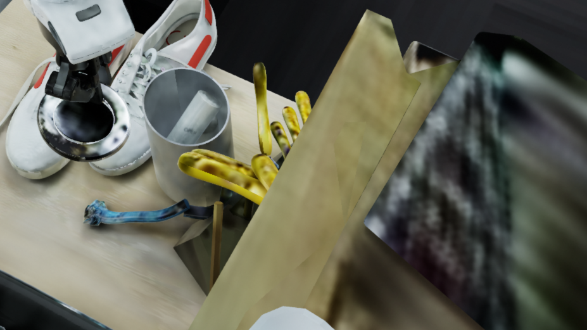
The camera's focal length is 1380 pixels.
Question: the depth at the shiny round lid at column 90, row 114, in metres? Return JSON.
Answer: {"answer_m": 1.4}

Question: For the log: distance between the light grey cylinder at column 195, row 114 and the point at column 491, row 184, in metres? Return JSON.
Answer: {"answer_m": 0.4}

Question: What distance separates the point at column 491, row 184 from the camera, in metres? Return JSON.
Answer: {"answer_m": 1.2}

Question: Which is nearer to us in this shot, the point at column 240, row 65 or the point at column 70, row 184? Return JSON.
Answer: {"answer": "point at column 70, row 184"}

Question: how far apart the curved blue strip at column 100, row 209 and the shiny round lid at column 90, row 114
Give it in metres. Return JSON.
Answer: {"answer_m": 0.2}

